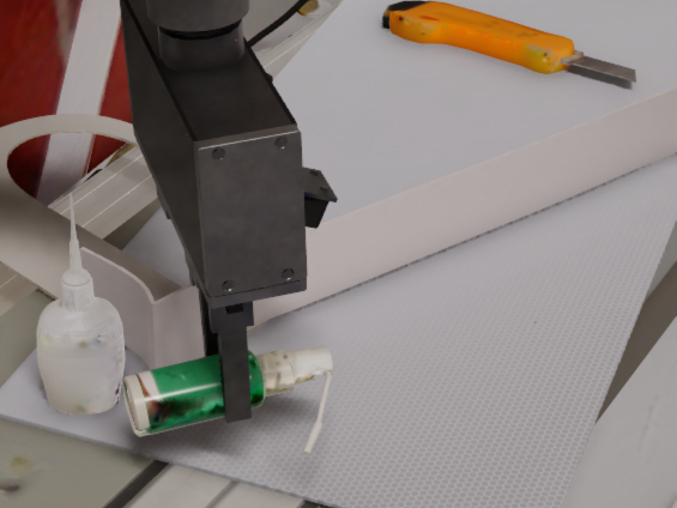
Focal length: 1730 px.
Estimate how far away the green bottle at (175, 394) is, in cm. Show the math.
Real size ≈ 3.0 cm
Opposite edges: (168, 365), (183, 426)
Size in pixels = √((183 - 168)² + (426 - 365)²) = 63 px
Distance from the camera = focal length × real size / size in pixels = 1730 × 3.0 / 63 = 82.4 cm
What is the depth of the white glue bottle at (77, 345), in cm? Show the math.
Real size ≈ 4.5 cm
Opposite edges: (37, 345), (124, 345)
Size in pixels = 124 - 37 = 87 px
Distance from the camera = focal length × real size / size in pixels = 1730 × 4.5 / 87 = 89.5 cm
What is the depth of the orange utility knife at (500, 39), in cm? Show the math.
Real size ≈ 18.7 cm
Opposite edges: (391, 13), (634, 72)
Size in pixels = √((634 - 391)² + (72 - 13)²) = 250 px
Distance from the camera = focal length × real size / size in pixels = 1730 × 18.7 / 250 = 129.4 cm
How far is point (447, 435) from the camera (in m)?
0.90
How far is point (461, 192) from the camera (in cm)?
103.5
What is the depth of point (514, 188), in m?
1.06
